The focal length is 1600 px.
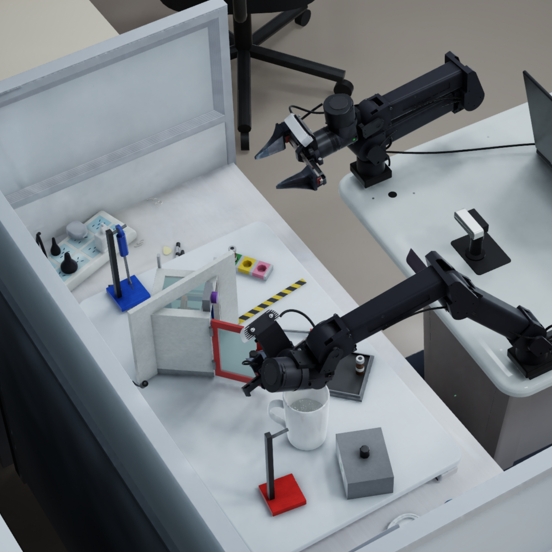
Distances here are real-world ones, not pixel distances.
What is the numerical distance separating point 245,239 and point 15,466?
0.96 meters

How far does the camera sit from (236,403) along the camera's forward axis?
3029 mm

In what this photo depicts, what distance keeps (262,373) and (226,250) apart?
0.59m

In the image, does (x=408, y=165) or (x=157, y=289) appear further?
(x=408, y=165)

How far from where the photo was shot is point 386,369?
10.089ft

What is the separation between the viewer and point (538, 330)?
117.79 inches

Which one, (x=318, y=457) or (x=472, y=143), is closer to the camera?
(x=318, y=457)

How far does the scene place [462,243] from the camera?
3346mm

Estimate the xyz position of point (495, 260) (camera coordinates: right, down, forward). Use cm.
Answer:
(45.4, -3.2, 331.1)

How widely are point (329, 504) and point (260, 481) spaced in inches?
5.31

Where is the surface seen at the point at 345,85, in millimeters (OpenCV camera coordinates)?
(206, -564, 4746)

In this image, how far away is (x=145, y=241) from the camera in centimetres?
339.9

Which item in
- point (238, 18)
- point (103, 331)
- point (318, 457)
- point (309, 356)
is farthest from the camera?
point (238, 18)

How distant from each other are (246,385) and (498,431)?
91.2 cm

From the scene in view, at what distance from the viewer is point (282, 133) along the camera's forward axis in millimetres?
3320

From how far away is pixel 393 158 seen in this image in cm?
353.3

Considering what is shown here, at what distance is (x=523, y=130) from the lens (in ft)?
11.75
